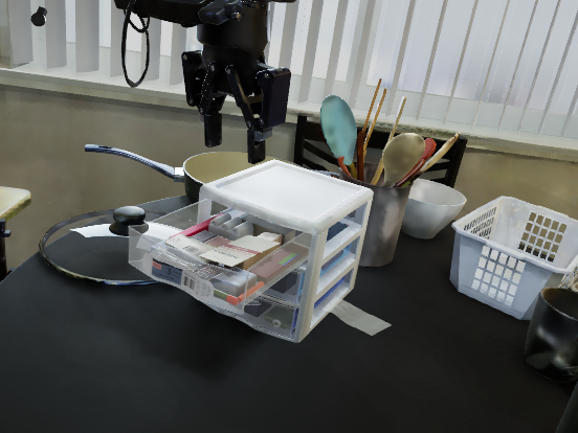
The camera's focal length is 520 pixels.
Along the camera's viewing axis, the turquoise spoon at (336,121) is 875 millimeters out.
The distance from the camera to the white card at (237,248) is 612 millimeters.
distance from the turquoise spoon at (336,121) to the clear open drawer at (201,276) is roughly 434 millimeters
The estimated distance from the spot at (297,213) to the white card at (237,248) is 96 millimeters.
